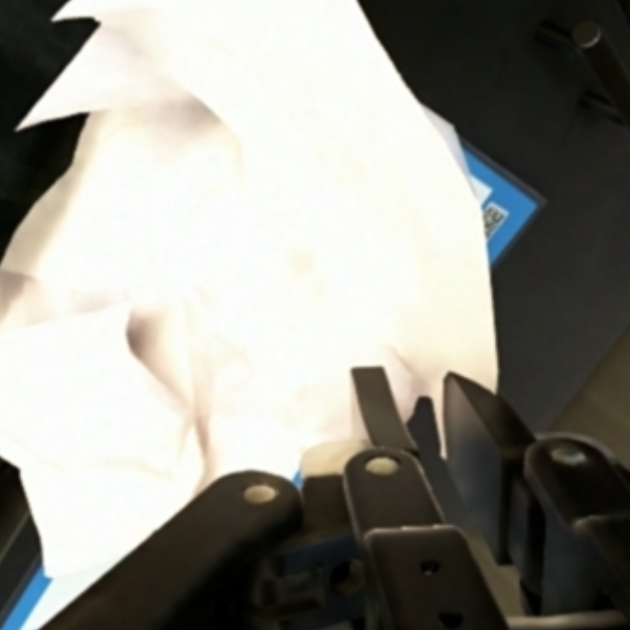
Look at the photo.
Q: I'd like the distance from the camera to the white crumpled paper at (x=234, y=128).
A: The scene depth at the white crumpled paper at (x=234, y=128) is 0.20 m.
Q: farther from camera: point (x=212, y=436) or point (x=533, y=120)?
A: Looking at point (x=212, y=436) and point (x=533, y=120), the one further back is point (x=533, y=120).
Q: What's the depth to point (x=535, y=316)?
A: The distance between the lens and point (x=535, y=316) is 0.62 m.
